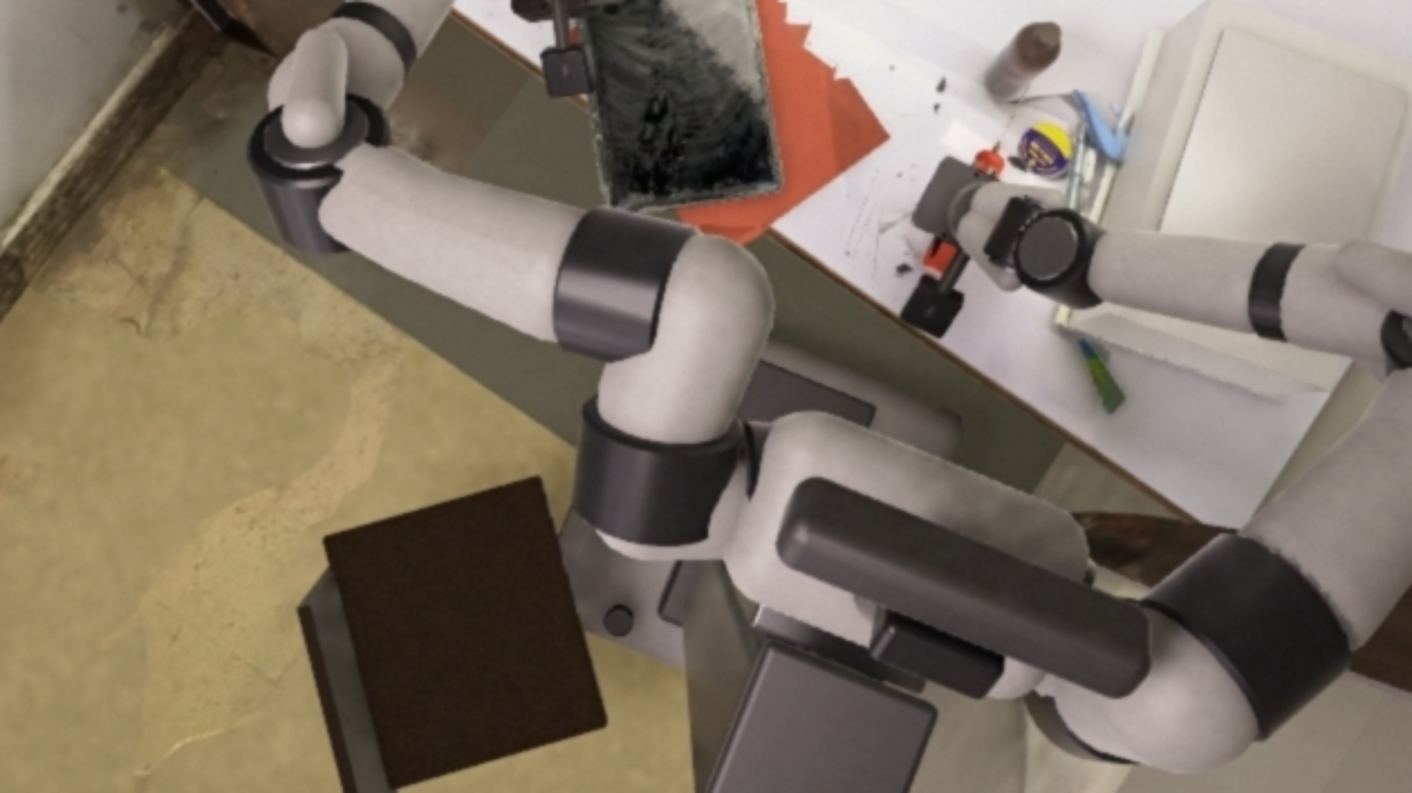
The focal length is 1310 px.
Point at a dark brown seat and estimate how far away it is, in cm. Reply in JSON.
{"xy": [480, 686], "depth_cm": 150.2}
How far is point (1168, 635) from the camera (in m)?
0.64
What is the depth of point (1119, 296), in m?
0.91
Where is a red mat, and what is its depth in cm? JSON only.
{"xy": [837, 124], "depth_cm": 125.7}
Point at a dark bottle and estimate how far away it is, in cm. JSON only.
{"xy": [1014, 54], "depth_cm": 115.4}
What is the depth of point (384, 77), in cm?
87.2
